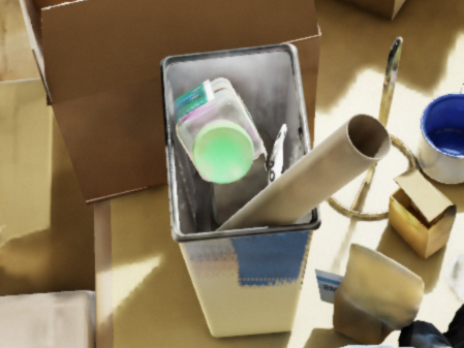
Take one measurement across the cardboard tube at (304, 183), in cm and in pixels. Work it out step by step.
Actual size ≈ 4.5 cm
Edge pixels: (290, 166), (320, 203)
Size in the image = sqrt((320 - 290)^2 + (203 - 166)^2) = 48 px
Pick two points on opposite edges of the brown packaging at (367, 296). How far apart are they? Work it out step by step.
Actual size ≈ 12.4 cm
Edge pixels: (315, 270), (414, 319)
Size in the image = sqrt((414 - 315)^2 + (319 - 270)^2) = 110 px
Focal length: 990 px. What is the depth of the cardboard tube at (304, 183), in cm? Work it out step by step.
Depth = focal length * actual size / size in the image = 990 * 4.5 / 48 = 92.8 cm
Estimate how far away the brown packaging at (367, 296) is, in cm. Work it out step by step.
Depth = focal length * actual size / size in the image = 990 * 12.4 / 110 = 111.6 cm
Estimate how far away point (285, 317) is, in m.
1.233
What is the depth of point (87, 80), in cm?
115.9
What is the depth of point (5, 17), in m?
2.557
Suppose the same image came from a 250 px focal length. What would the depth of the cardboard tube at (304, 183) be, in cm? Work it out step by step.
Depth = focal length * actual size / size in the image = 250 * 4.5 / 48 = 23.4 cm
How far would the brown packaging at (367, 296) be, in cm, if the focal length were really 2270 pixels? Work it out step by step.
Depth = focal length * actual size / size in the image = 2270 * 12.4 / 110 = 255.9 cm
